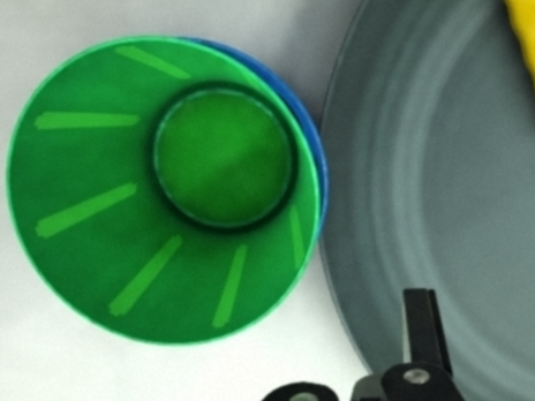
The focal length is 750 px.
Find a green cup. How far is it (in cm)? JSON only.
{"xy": [130, 165], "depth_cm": 25.1}
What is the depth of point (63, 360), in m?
0.314
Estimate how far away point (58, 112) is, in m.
0.199
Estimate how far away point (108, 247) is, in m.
0.227
